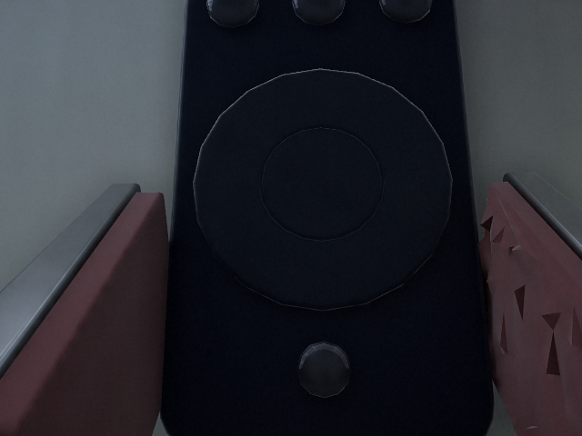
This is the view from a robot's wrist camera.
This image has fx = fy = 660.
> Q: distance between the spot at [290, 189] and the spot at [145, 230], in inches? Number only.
0.8
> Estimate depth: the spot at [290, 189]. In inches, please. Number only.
3.1
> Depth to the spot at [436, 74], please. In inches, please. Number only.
3.3
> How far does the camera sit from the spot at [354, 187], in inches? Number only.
3.1
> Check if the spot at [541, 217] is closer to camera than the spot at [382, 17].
Yep.
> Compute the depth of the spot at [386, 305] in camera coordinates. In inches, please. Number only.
3.0
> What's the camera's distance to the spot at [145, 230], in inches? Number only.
2.7
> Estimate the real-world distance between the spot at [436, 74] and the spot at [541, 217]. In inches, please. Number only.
1.1
